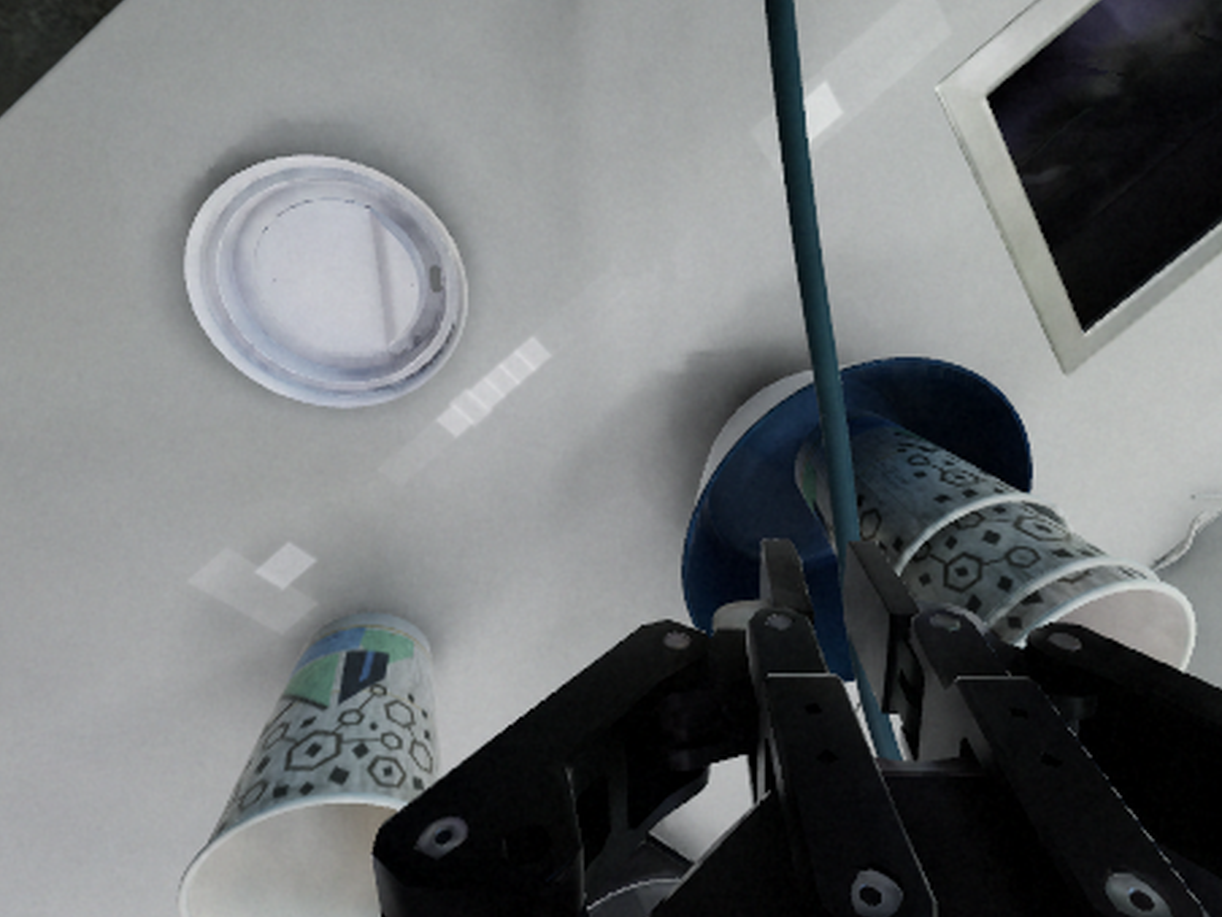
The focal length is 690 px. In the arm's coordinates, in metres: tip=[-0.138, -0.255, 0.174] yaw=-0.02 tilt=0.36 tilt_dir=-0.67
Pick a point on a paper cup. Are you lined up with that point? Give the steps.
Paper cup: pixel (350, 683)
Going straight down, the gripper lands at: (655, 349)
Gap right in the picture ≈ -0.145 m
Gap up in the picture ≈ -0.114 m
Picture right, in the arm's axes = (cos(yaw), sin(yaw)) = (cos(-0.02), sin(-0.02)) = (1.000, -0.020)
Picture up, in the arm's axes = (-sin(yaw), cos(yaw)) = (0.020, 1.000)
Move = gap right × picture right + gap up × picture up = -0.145 × (1.000, -0.020) + (-0.114) × (0.020, 1.000) = (-0.147, -0.111) m
New position = tip + move = (-0.138, -0.255) + (-0.147, -0.111) = (-0.285, -0.366) m
Distance to move = √((-0.147)² + (-0.111)²) = 0.184 m
Lined up (within 0.02 m)? 0.184 ≥ 0.02, so no
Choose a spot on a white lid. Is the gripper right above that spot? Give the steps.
White lid: pixel (279, 285)
Going straight down, the gripper lands at: (655, 349)
Gap right in the picture ≈ -0.147 m
Gap up in the picture ≈ 0.040 m
Picture right, in the arm's axes = (cos(yaw), sin(yaw)) = (cos(-0.02), sin(-0.02)) = (1.000, -0.020)
Picture up, in the arm's axes = (-sin(yaw), cos(yaw)) = (0.020, 1.000)
Move = gap right × picture right + gap up × picture up = -0.147 × (1.000, -0.020) + 0.040 × (0.020, 1.000) = (-0.146, 0.043) m
New position = tip + move = (-0.138, -0.255) + (-0.146, 0.043) = (-0.284, -0.212) m
Distance to move = √((-0.146)² + 0.043²) = 0.152 m
Lined up (within 0.02 m)? 0.152 ≥ 0.02, so no
